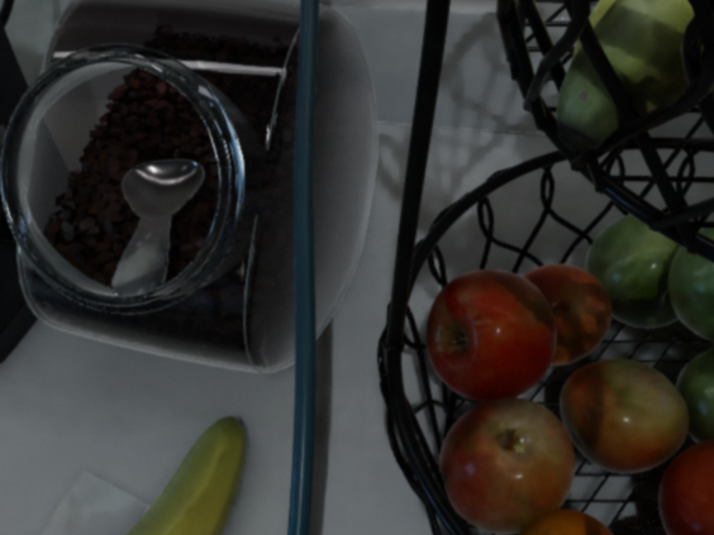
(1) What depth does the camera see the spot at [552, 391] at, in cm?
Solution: ~45 cm
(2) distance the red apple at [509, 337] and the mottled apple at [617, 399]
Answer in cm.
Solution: ~6 cm
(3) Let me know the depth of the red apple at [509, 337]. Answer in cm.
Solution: ~36 cm
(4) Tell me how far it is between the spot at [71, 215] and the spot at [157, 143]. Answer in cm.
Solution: ~6 cm
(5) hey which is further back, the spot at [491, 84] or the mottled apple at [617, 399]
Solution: The spot at [491, 84]
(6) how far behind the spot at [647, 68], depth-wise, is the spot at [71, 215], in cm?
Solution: ~29 cm
